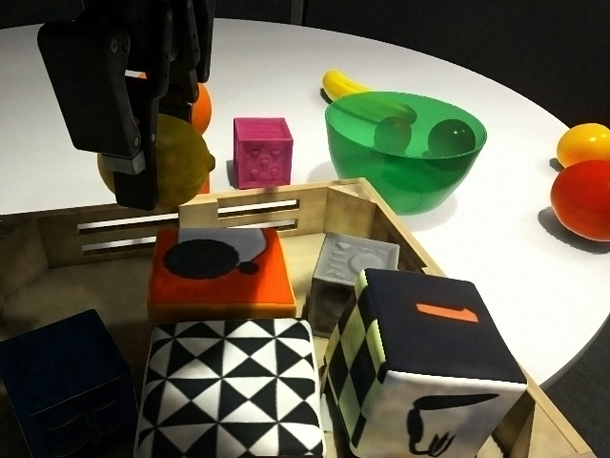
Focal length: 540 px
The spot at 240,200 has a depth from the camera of 0.44m.
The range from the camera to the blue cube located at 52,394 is 0.27m.
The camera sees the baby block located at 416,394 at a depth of 0.26m.
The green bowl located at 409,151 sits 0.59m from the camera.
